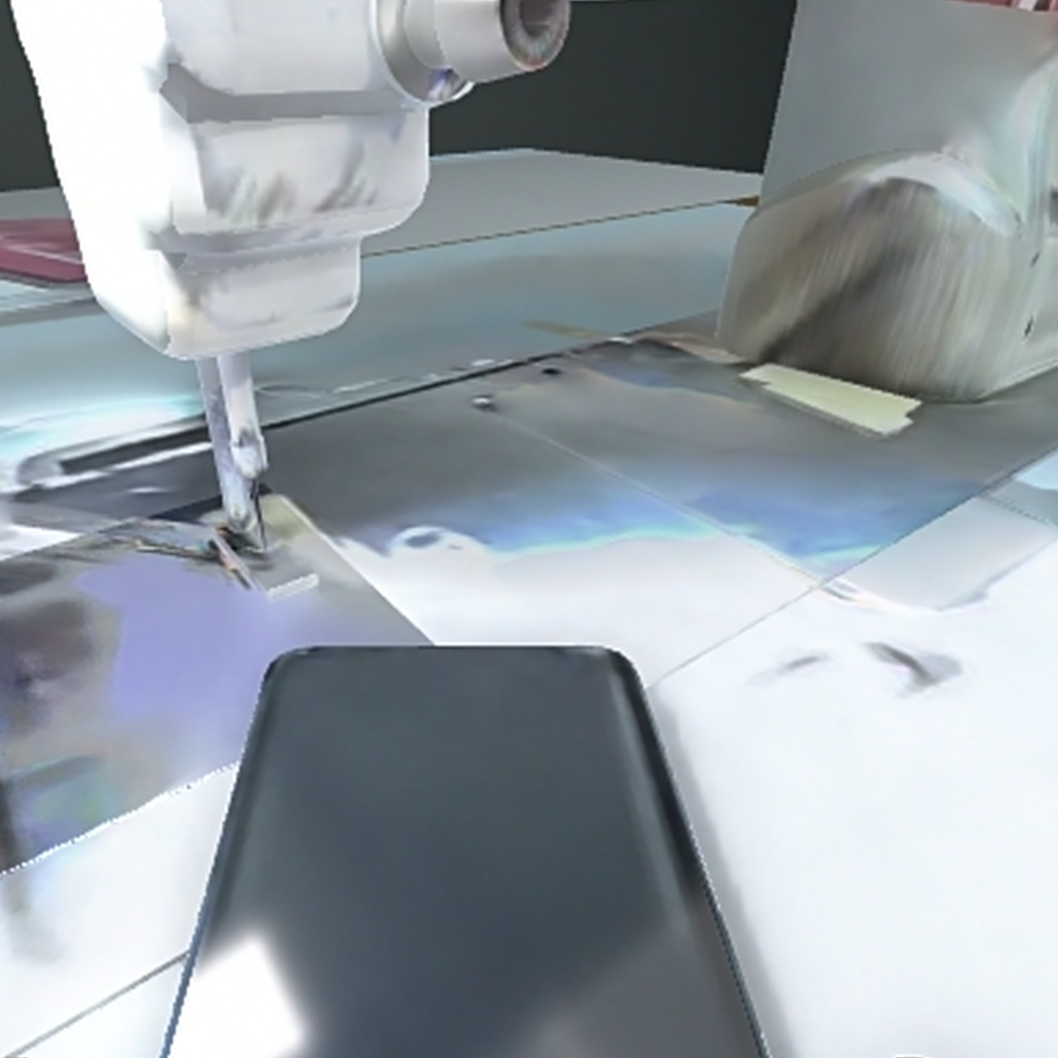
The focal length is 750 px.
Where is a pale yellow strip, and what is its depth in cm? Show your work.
Location: (861, 410)
Edges: (736, 376), (912, 422)
Size in pixels = sqrt((912 - 736)^2 + (422 - 376)^2) = 182 px
True size ≈ 6.6 cm
Distance = focal length * true size / size in pixels = 750 * 6.6 / 182 = 27.2 cm
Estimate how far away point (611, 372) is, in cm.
32.0
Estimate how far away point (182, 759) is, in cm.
14.3
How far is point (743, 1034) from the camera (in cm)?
9.2
